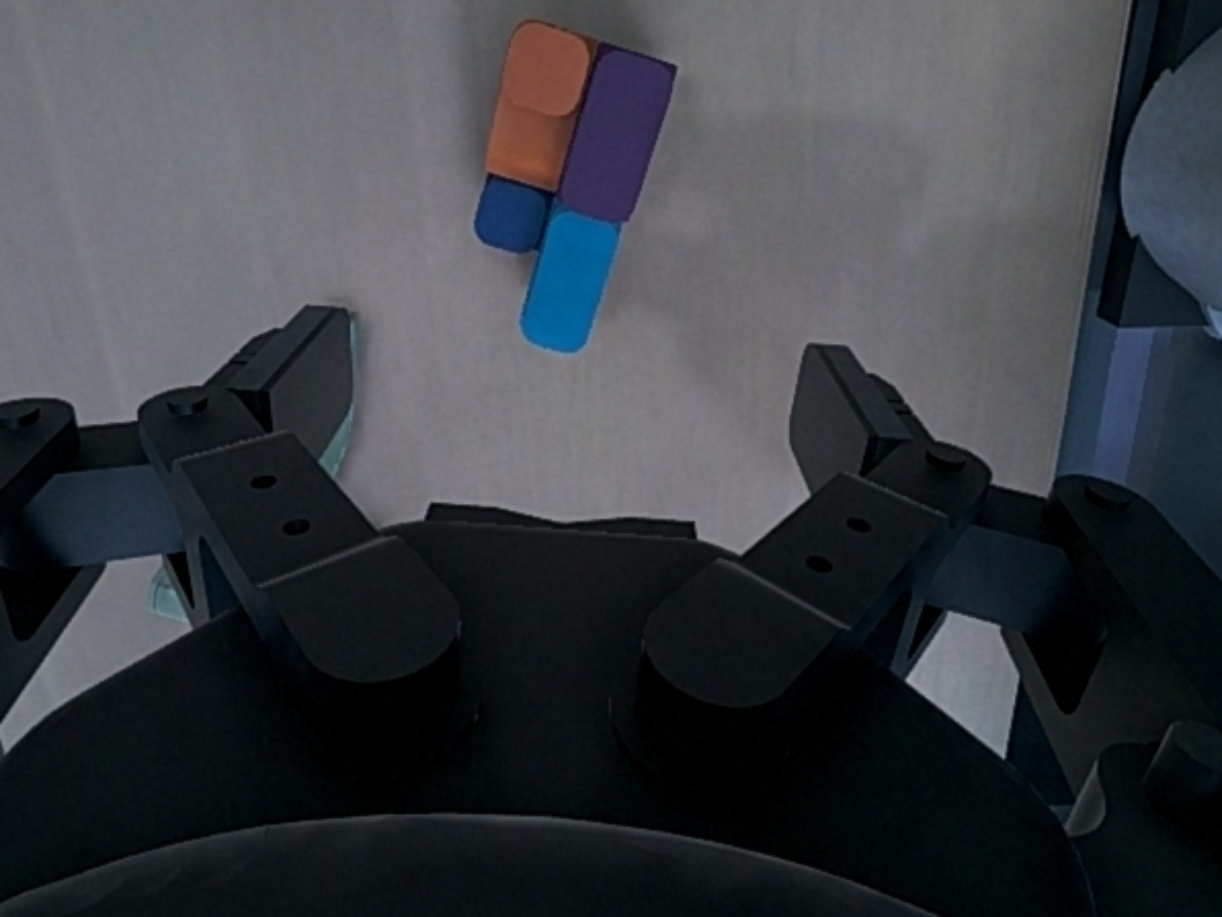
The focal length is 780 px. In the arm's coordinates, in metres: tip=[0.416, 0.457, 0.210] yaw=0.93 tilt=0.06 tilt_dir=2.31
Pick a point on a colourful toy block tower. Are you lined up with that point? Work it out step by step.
Colourful toy block tower: pixel (550, 156)
Spot straight below the gripper: (583, 215)
Offset right in the picture ~ -0.015 m
Offset up in the picture ~ 0.017 m
Picture right, in the arm's axes = (cos(yaw), sin(yaw)) = (cos(0.93), sin(0.93)) = (0.598, 0.802)
Picture up, in the arm's axes = (-sin(yaw), cos(yaw)) = (-0.802, 0.598)
Move = offset right * picture right + offset up * picture up = -0.015 * (0.598, 0.802) + 0.017 * (-0.802, 0.598) = (-0.023, -0.002) m
Goal = tip + move = (0.416, 0.457) + (-0.023, -0.002) = (0.393, 0.455) m
Length of the move = sqrt((-0.023)**2 + (-0.002)**2) = 0.023 m
Lined up (within 0.02 m)? 0.023 >= 0.02, so no
